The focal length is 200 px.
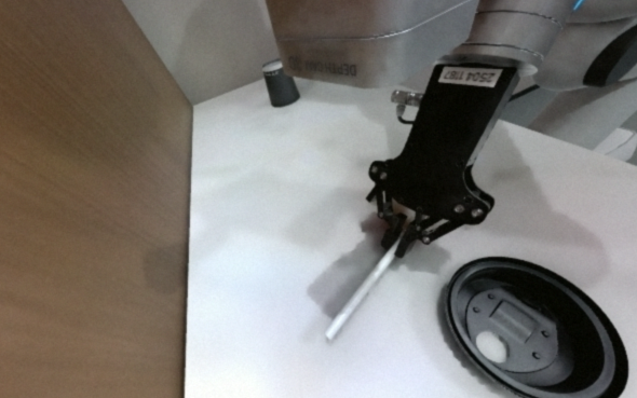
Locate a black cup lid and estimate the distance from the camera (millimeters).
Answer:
[574,338], 140 millimeters

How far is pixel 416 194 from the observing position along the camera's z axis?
15.8 centimetres

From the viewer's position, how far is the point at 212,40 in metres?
0.650

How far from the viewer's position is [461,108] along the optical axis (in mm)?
128

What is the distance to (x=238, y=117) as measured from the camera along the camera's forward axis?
0.567 m

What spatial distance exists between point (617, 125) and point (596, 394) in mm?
836

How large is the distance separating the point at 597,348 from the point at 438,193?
132 millimetres

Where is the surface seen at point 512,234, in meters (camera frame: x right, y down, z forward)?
(0.190, 0.035, 0.201)

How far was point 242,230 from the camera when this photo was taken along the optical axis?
28.1 cm

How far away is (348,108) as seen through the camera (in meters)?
0.457

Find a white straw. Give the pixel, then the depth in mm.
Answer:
(366, 286), 174 mm

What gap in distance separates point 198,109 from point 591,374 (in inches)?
35.73

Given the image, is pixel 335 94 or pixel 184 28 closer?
pixel 335 94

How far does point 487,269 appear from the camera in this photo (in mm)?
166

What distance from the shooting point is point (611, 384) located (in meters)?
0.117

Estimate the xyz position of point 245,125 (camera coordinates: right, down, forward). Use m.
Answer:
(-0.186, -0.185, 0.517)

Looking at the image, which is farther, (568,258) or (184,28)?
(184,28)

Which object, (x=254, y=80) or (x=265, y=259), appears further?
(x=254, y=80)

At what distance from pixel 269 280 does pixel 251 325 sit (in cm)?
4.4
